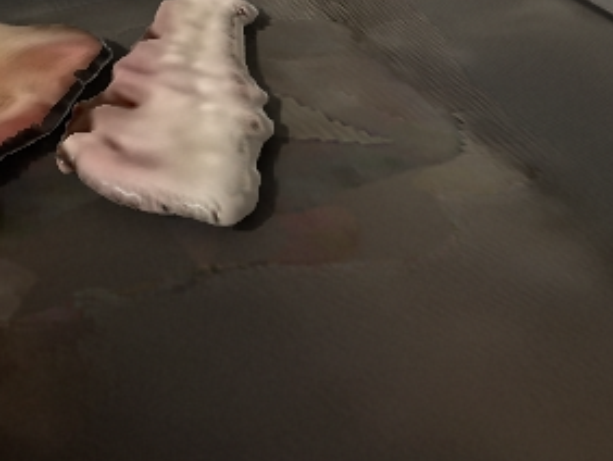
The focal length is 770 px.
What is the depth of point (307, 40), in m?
0.292
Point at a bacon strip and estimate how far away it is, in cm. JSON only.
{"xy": [172, 148], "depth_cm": 22.3}
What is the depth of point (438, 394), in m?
0.167
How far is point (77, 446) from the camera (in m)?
0.157
